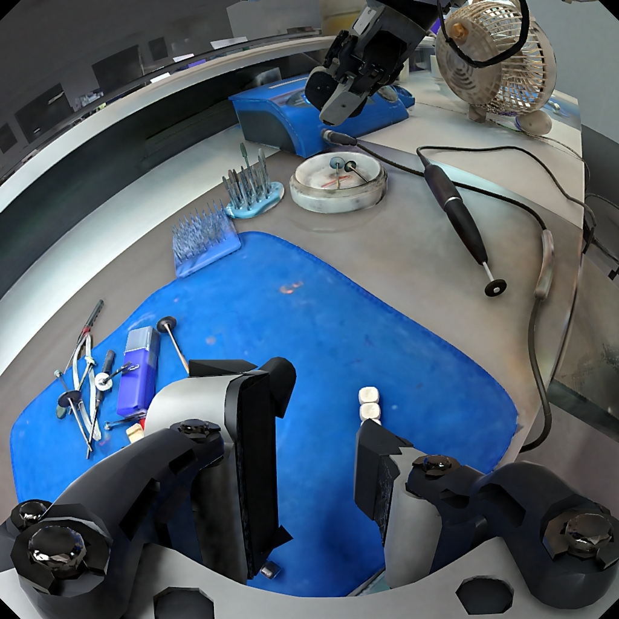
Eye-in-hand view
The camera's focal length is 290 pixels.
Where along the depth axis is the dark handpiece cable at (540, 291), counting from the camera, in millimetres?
152mm.
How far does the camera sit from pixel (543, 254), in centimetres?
18.2cm.
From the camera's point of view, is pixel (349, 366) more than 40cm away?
No.
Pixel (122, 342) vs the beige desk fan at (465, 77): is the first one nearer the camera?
Yes.
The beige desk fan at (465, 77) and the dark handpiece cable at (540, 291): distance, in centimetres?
38.7cm.
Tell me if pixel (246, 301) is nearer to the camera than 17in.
Yes.
